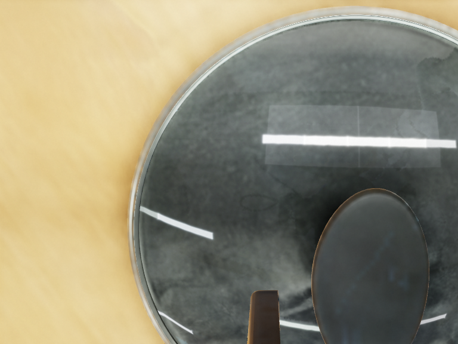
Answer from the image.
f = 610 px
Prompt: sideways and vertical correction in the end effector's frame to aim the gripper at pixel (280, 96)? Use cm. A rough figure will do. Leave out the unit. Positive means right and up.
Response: -3, 5

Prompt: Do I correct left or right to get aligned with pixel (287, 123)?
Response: left

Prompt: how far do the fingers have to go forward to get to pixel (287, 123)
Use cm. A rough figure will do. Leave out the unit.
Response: 6

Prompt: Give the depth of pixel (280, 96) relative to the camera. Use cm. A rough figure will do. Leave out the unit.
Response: 21

